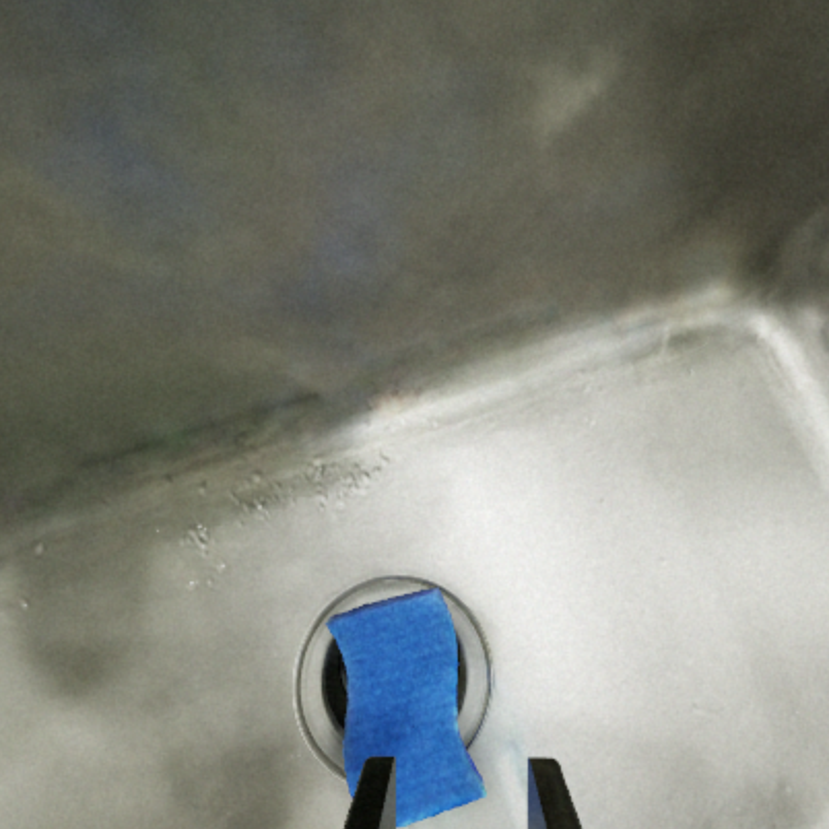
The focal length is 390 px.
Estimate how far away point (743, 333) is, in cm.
28.8
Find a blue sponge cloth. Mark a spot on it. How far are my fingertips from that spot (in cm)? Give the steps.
Where the fingertips would meet: pixel (460, 791), depth ≈ 9.5 cm
Blue sponge cloth: pixel (399, 660), depth ≈ 22.4 cm
Forward = object depth - fingertip depth = 22.4 - 9.5 = 12.9 cm
Right of the fingertips ≈ -3.3 cm
Down from the fingertips ≈ 3.0 cm
Total distance = √(forward² + right² + down²) = √(12.9² + (-3.3)² + 3.0²) = 13.6 cm
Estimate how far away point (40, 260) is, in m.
0.13
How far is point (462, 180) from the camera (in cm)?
15.3
